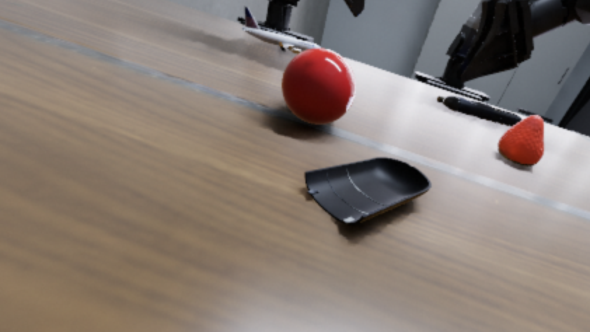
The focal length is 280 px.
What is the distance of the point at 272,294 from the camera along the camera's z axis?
95mm

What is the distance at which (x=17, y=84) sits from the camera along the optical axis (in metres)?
0.189

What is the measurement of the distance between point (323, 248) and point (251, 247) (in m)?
0.028

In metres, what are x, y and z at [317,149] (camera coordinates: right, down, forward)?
(0.018, -0.011, 0.193)

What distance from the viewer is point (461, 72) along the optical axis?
43.7 cm

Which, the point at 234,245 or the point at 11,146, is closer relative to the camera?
the point at 234,245

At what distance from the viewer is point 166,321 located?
0.085 metres

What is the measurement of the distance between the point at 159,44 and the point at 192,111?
18.6cm

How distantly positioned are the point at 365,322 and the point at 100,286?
78 millimetres

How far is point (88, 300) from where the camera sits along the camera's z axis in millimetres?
88

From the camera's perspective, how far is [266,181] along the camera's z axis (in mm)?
150

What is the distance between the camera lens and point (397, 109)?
334 mm

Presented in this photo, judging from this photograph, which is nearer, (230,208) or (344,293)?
(344,293)

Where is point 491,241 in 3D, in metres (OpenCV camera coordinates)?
(0.107, 0.041, 0.137)

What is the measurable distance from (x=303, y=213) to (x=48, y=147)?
0.112 meters

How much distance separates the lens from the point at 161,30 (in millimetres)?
411

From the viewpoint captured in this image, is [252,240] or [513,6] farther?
[513,6]

